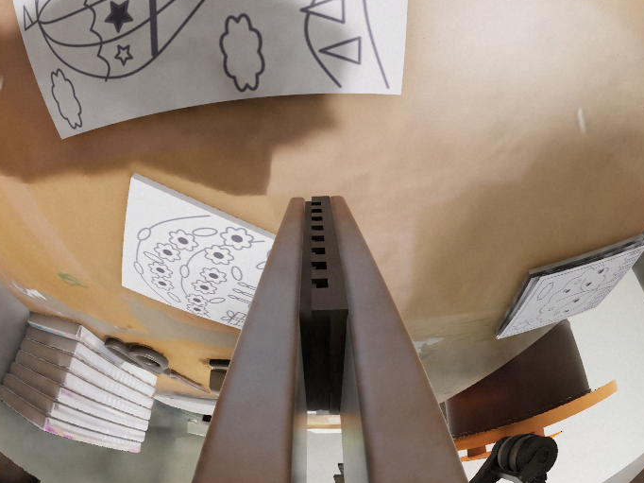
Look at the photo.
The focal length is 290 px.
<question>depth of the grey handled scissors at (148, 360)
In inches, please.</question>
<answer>10.4 in</answer>
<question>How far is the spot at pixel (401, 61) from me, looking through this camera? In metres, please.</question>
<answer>0.063 m</answer>
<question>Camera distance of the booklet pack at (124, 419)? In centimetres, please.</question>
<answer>25.0 cm</answer>
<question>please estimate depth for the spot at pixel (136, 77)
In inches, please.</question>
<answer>2.4 in</answer>
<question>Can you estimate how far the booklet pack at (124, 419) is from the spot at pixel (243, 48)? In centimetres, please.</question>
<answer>40.1 cm</answer>
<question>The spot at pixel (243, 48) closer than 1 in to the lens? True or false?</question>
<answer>False</answer>
